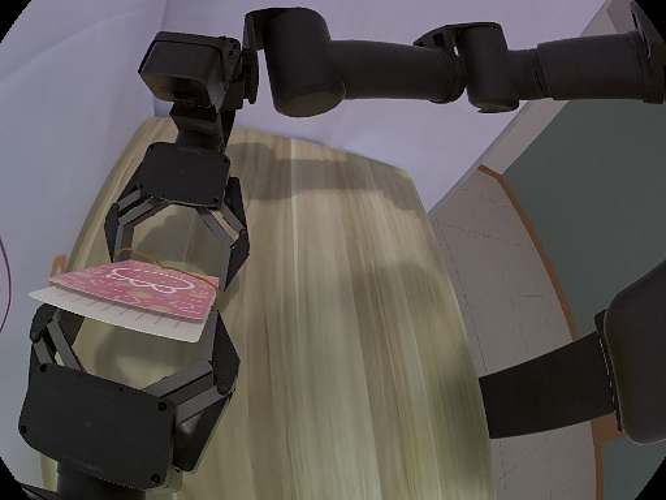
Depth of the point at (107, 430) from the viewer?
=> Depth: 6.6 cm.
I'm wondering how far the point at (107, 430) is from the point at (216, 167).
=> Somewhere around 19.6 cm.
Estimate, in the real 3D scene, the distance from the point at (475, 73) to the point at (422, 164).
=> I get 35.4 cm.
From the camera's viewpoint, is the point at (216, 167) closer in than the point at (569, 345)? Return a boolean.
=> True
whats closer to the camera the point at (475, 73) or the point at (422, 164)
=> That would be the point at (475, 73).
